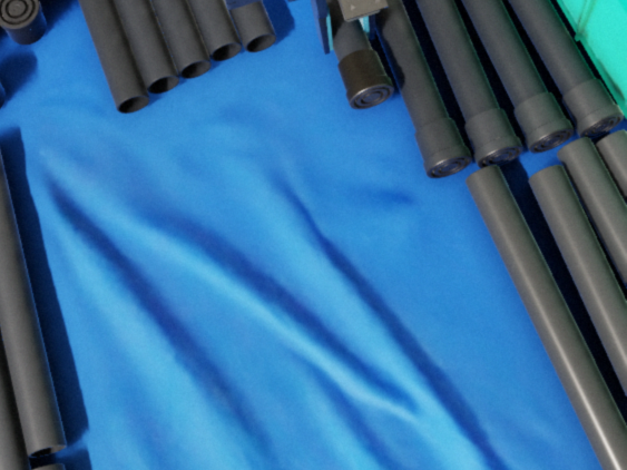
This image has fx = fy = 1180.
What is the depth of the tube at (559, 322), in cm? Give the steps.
True size ≈ 2.4 cm
Endpoints: (537, 333), (572, 316)
Size in pixels = √((572 - 537)² + (333 - 316)²) = 39 px
Depth = focal length · true size / size in pixels = 1180 · 2.4 / 39 = 72.6 cm
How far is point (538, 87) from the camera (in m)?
0.81
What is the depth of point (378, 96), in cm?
81.1
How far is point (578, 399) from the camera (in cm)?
73.3
